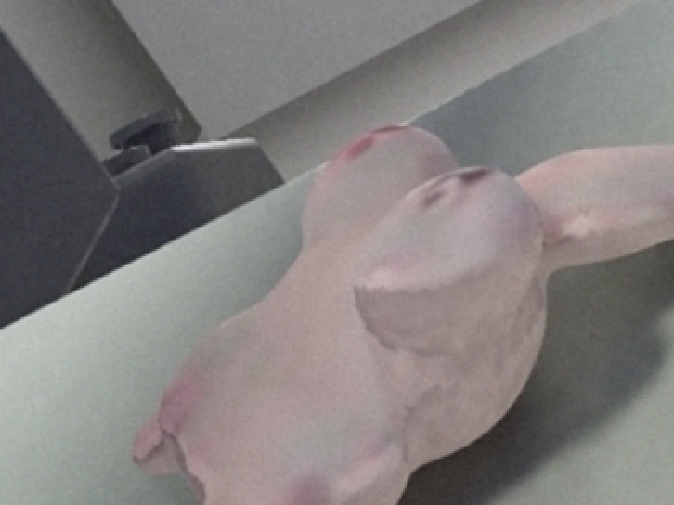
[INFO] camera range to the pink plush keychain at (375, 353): 23.3 cm
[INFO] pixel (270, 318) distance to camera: 25.6 cm
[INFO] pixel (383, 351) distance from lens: 23.2 cm
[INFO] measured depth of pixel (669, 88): 32.3 cm
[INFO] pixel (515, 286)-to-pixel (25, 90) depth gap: 35.7 cm
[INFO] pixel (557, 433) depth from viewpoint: 24.2 cm
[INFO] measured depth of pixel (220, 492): 23.4 cm
